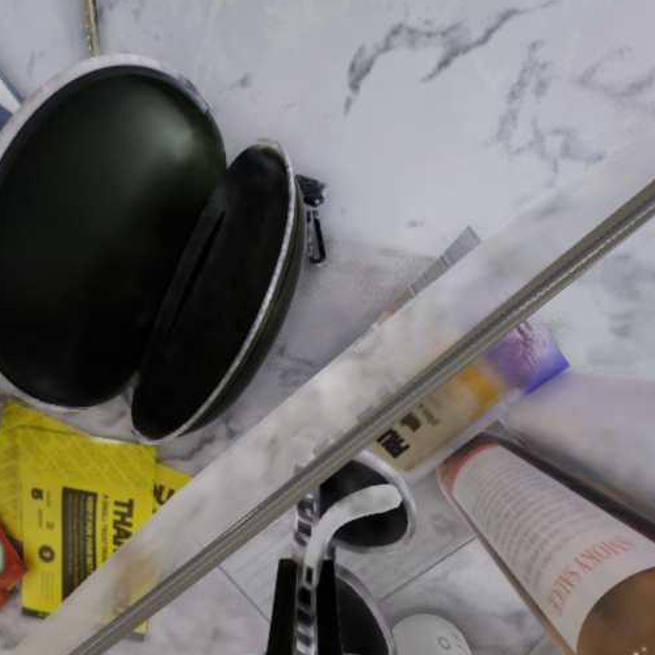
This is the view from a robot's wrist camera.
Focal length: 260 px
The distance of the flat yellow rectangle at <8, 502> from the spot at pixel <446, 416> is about 12.0 inches.
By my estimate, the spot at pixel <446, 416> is 5.2 inches from the camera.
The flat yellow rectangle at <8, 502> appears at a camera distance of 5.8 inches.
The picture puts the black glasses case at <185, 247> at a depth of 5.7 inches.
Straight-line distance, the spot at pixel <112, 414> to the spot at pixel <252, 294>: 5.0 inches.
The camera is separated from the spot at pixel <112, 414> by 6.1 inches.
